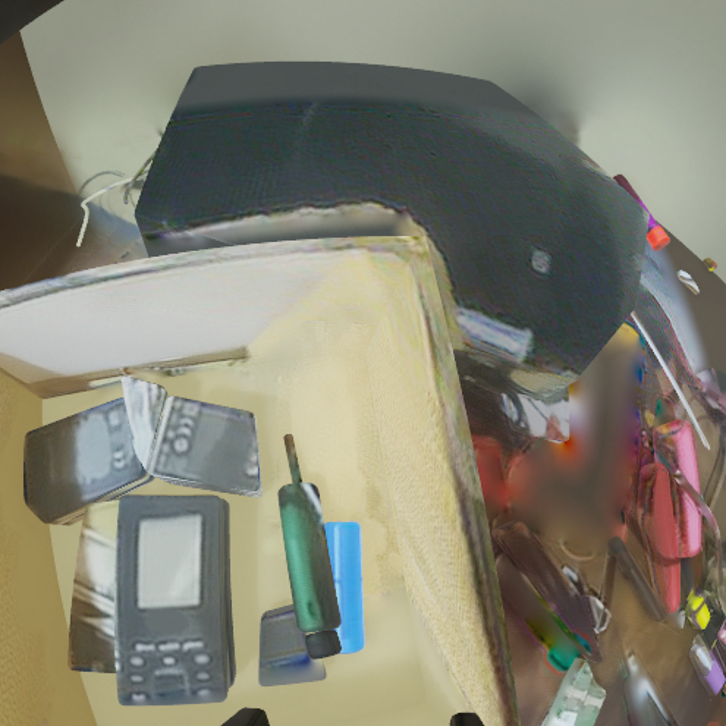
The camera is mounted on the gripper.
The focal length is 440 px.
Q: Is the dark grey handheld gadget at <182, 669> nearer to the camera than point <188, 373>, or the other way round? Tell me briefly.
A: I'd say the dark grey handheld gadget at <182, 669>.
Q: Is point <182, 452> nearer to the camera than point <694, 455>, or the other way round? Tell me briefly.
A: I'd say point <182, 452>.
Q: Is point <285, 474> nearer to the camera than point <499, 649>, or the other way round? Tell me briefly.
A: I'd say point <499, 649>.
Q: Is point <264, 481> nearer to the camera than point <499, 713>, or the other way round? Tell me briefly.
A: I'd say point <499, 713>.
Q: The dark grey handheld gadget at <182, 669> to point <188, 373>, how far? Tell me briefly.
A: I get 14.6 centimetres.
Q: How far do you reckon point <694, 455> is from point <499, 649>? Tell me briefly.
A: 24.6 centimetres
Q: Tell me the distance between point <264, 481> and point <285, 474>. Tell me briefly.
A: Around 1.1 centimetres.
